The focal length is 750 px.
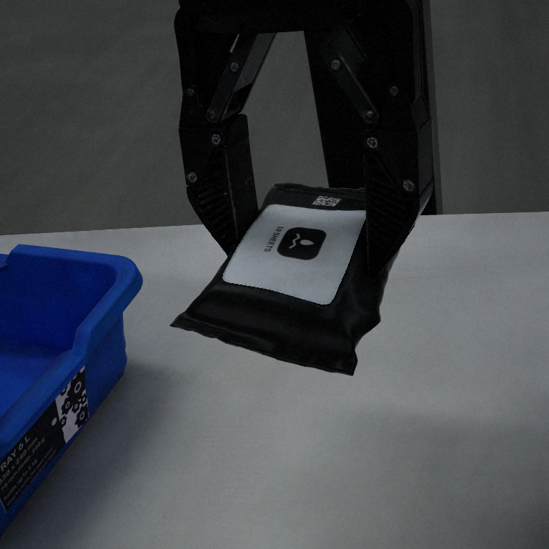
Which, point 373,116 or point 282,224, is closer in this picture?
point 373,116

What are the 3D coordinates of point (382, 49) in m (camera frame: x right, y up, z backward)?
(0.045, 0.093, -0.314)

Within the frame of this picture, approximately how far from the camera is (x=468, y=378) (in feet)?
1.50

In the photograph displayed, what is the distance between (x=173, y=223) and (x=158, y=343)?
1.74 meters

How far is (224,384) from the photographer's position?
0.49 meters

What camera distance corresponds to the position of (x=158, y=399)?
1.612 ft

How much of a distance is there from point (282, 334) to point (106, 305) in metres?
0.16

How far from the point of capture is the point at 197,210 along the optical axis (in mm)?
371

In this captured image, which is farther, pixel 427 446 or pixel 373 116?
pixel 427 446

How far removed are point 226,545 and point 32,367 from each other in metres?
0.22

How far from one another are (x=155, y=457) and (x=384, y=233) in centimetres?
20.7

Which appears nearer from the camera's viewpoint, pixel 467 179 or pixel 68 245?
pixel 68 245

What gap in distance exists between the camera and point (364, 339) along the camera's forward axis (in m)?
0.50

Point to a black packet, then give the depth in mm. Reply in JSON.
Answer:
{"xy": [302, 319], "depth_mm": 330}

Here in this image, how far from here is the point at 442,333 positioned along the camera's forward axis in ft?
1.63

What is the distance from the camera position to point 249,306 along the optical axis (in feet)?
1.11

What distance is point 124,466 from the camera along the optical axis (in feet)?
1.47

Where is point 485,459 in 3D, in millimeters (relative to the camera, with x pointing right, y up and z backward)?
(114, -100, -407)
